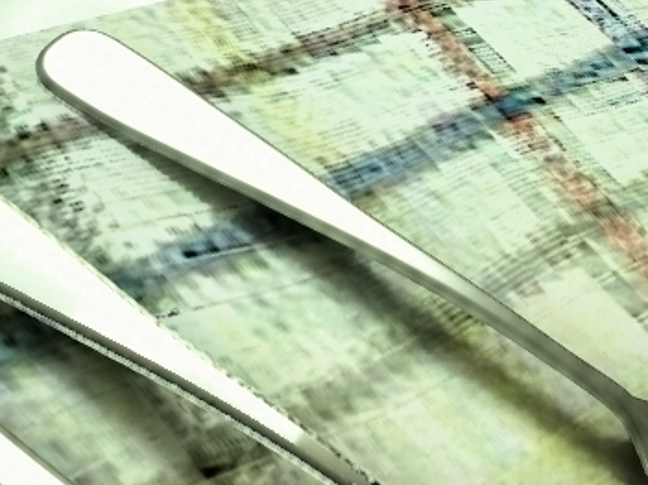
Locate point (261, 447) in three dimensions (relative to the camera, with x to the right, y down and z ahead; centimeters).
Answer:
(-0.9, 2.9, 14.5)

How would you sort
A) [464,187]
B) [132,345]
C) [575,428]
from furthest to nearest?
[464,187]
[575,428]
[132,345]

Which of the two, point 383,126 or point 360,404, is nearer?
point 360,404

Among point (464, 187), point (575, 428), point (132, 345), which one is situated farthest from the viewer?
point (464, 187)

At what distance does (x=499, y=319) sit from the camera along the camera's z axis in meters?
0.159

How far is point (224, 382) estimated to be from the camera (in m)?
0.138

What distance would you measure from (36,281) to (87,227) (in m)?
0.016

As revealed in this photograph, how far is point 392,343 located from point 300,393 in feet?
0.060

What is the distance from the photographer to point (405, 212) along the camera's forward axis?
6.94 inches

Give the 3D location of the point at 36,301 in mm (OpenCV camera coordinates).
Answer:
(-40, 8, 141)

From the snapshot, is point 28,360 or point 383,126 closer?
point 28,360

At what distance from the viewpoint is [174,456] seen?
0.462 ft

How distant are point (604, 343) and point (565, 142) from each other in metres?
0.044

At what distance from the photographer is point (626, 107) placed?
20.9cm

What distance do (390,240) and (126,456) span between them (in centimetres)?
5.3

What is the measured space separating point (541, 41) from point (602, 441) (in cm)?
9.1

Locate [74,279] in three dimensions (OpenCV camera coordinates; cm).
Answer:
(-3.5, 0.5, 14.4)

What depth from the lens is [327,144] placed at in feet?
0.592

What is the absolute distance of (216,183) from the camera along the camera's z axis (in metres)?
0.168

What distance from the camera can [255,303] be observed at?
0.158 metres

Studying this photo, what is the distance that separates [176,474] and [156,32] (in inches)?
3.29

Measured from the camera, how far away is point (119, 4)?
188mm
